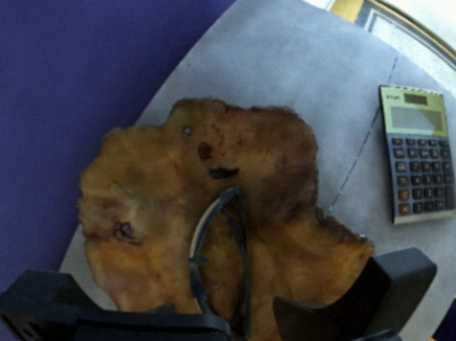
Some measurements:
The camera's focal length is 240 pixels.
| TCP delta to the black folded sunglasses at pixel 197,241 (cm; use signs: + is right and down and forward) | (-2, -3, 3) |
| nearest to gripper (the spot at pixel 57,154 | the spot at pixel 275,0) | spot at pixel 57,154 |
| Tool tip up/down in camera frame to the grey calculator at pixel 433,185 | up |
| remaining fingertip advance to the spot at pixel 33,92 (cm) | 6 |
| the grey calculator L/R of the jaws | right |
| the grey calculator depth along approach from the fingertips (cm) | 5 |
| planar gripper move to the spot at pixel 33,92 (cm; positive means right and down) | (-15, -15) |
